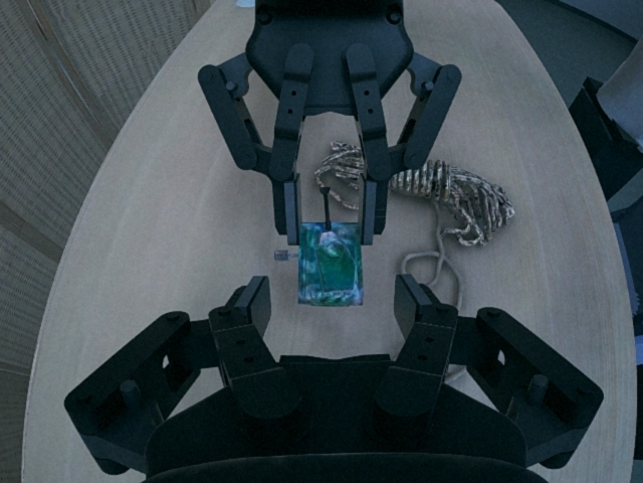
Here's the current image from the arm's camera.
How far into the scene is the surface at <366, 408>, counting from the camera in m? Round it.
Approx. 0.06 meters
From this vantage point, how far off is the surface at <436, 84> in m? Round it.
Approx. 0.14 meters
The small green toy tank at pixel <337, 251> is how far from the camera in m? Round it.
Approx. 0.16 meters
